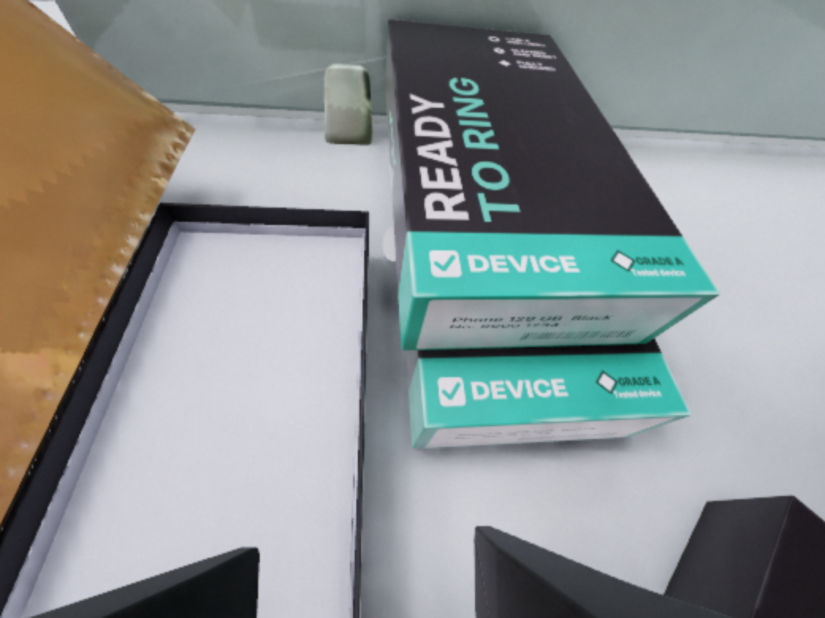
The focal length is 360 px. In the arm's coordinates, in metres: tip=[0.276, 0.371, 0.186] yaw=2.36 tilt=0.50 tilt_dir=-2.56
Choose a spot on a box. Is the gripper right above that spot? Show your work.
Box: at (531, 160)
Where the gripper would land: (365, 549)
Error right in the image ≈ 0.058 m
Error up in the image ≈ 0.134 m
Image right, in the arm's axes = (cos(yaw), sin(yaw)) = (cos(2.36), sin(2.36)) = (-0.710, 0.704)
Image up, in the arm's axes = (-sin(yaw), cos(yaw)) = (-0.704, -0.710)
Move = error right · image right + error up · image up = 0.058 · (-0.710, 0.704) + 0.134 · (-0.704, -0.710) = (-0.136, -0.054) m
New position = tip + move = (0.276, 0.371) + (-0.136, -0.054) = (0.140, 0.317) m
Distance to move = √((-0.136)² + (-0.054)²) = 0.146 m
Lined up (within 0.02 m)? 0.146 ≥ 0.02, so no
